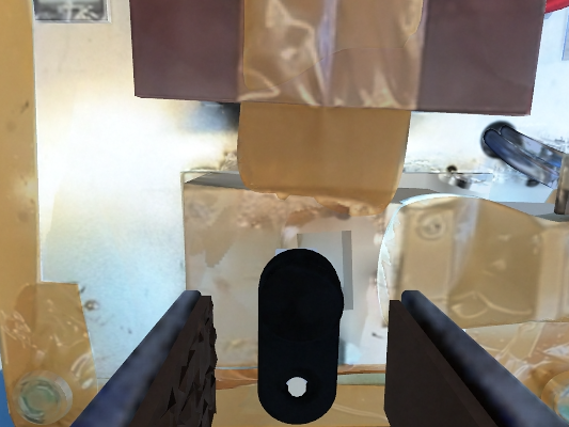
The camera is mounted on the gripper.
How far does the camera sit from point (505, 246)?
1) 11.7 cm
2) 6.4 cm
3) 21.4 cm
Answer: 1
what depth is point (293, 126) at
1) 16.4 cm
2) 25.4 cm
3) 6.8 cm
4) 10.6 cm
Answer: 4
What depth does the camera see point (89, 337) at?
1) 32.4 cm
2) 19.6 cm
Answer: 2
